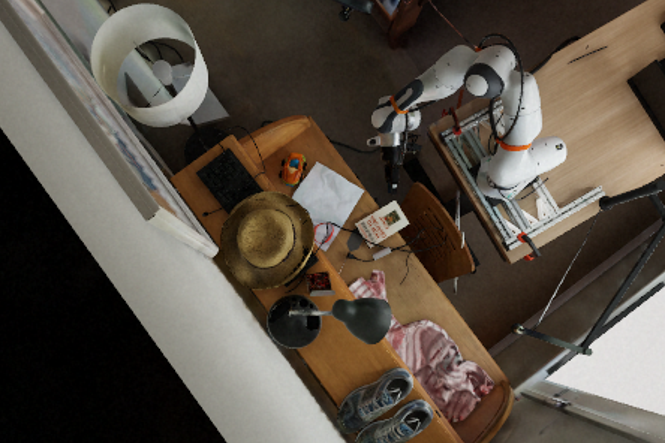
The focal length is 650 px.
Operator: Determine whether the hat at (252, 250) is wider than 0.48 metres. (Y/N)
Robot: N
